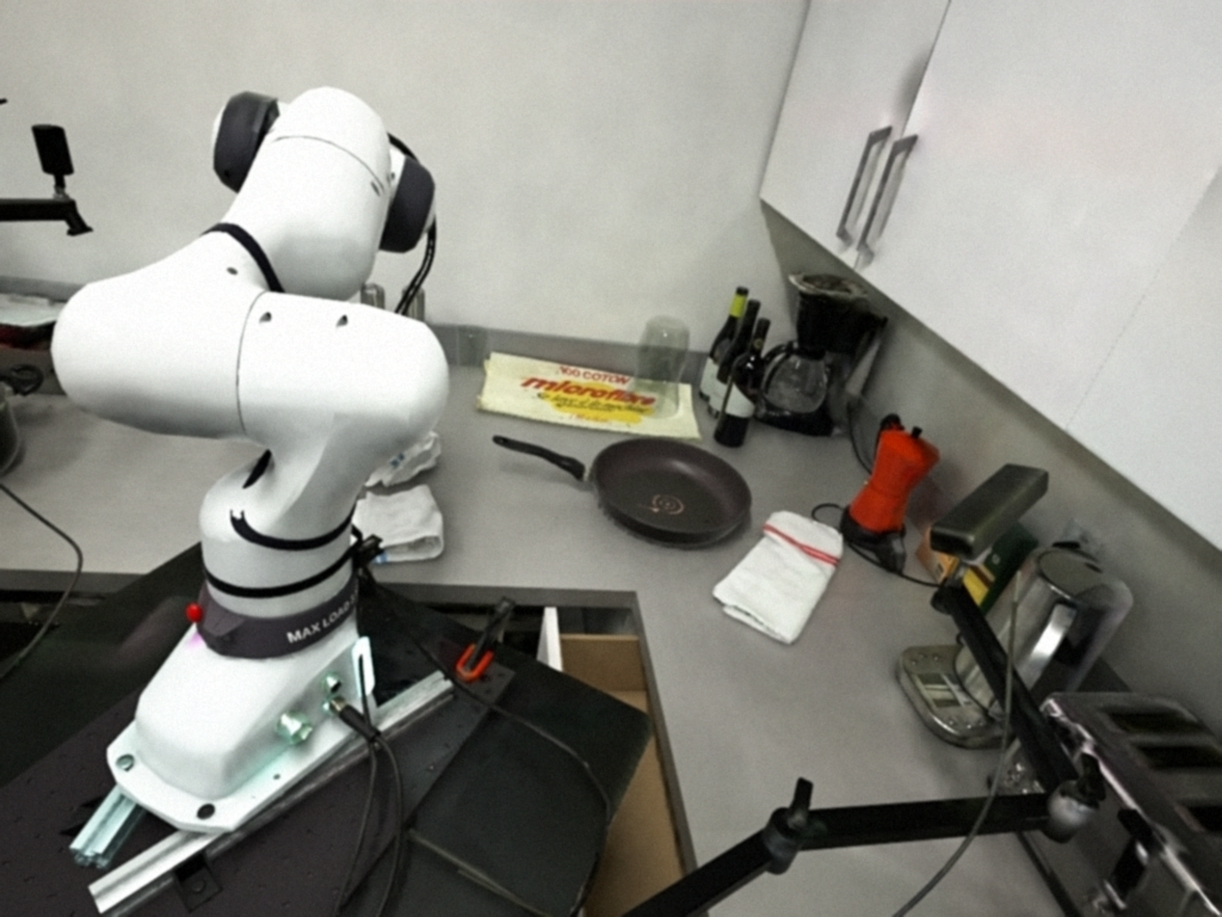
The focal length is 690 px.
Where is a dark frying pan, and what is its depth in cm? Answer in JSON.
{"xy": [671, 482], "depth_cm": 142.6}
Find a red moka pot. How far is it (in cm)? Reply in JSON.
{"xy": [903, 466], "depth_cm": 124.3}
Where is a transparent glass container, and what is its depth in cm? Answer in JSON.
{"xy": [645, 395], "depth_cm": 162.9}
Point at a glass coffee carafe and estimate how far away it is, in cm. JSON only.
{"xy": [804, 386], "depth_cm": 167.5}
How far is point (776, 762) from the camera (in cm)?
91.0
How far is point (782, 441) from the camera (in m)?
1.67
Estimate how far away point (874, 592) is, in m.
1.24
